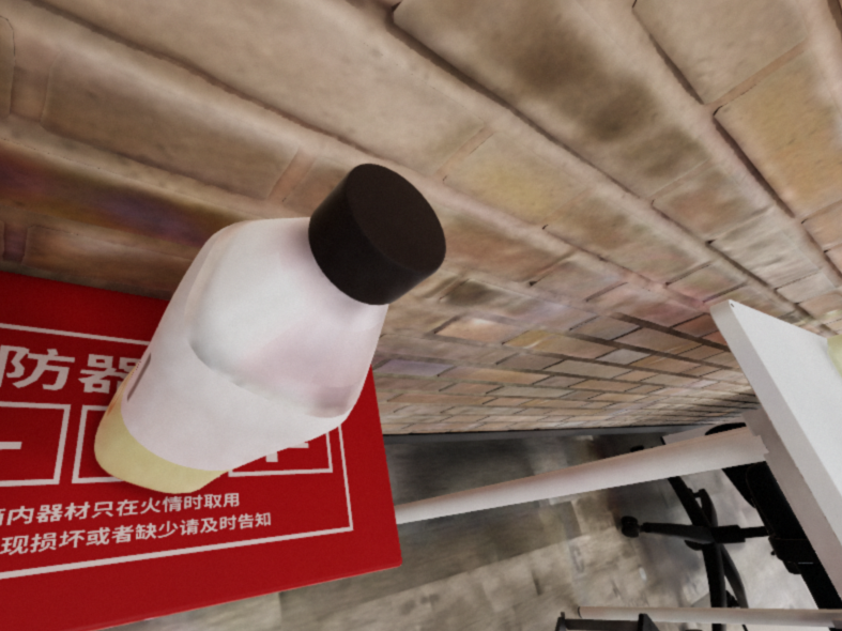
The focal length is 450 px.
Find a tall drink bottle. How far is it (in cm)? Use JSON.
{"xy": [279, 364], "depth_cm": 14.0}
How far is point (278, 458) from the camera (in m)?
0.330
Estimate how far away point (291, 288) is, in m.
0.133
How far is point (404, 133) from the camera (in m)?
0.236
